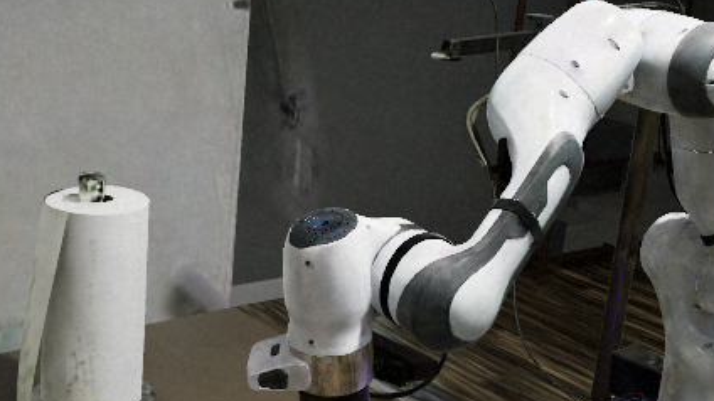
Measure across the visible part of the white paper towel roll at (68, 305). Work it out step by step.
Real size ≈ 15.2 cm
Edges: (26, 303), (144, 309)
Size in the image = √((144 − 26)² + (309 − 303)²) = 118 px
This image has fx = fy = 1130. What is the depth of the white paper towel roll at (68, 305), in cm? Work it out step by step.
Depth = focal length × real size / size in the image = 1130 × 15.2 / 118 = 145.6 cm
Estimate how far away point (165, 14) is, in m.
2.396
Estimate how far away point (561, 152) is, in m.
1.126
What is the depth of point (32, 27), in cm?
223.2
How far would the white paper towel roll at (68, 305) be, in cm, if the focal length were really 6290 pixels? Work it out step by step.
Depth = focal length × real size / size in the image = 6290 × 15.2 / 118 = 810.2 cm
